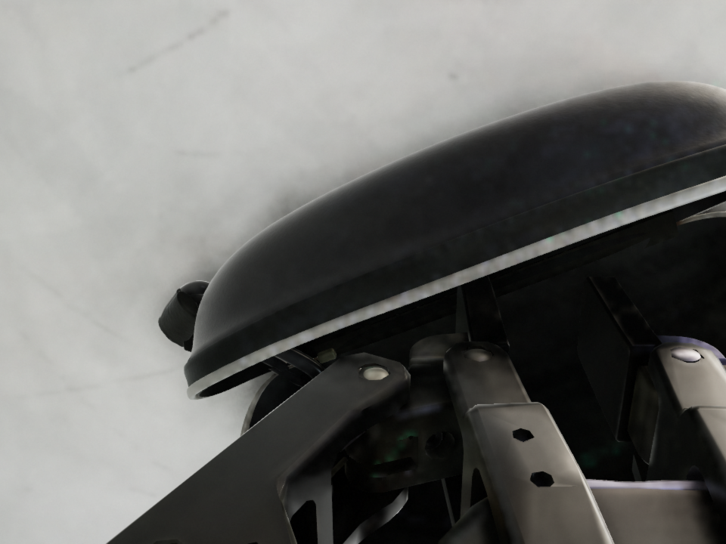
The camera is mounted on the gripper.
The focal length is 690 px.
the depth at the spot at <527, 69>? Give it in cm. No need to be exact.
18 cm
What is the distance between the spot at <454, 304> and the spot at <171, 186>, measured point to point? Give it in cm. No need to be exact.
9 cm
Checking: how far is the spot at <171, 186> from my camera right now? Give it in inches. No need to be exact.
8 in
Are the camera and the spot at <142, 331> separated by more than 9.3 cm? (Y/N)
Y
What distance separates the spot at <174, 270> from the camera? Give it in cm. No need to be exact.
20 cm
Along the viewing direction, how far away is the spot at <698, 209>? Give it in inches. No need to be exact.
7 in
